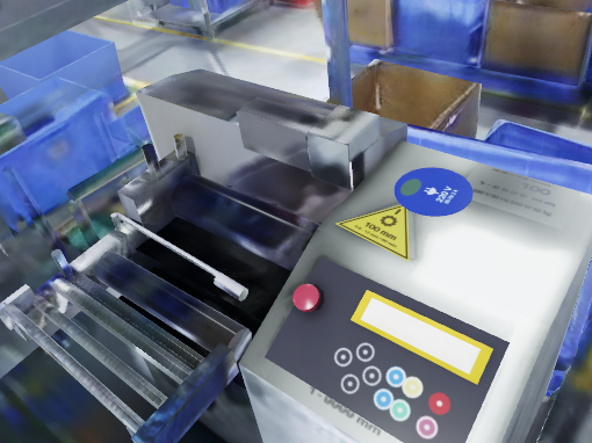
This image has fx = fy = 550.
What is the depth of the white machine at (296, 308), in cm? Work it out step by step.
True size ≈ 43.7 cm
Opposite edges: (114, 229), (536, 413)
Size in the image = √((536 − 114)² + (413 − 229)²) = 460 px
Distance from the camera = focal length × true size / size in the image = 550 × 43.7 / 460 = 52.2 cm
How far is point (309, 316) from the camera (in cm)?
43.3
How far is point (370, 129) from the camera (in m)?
0.496
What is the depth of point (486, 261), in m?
0.417
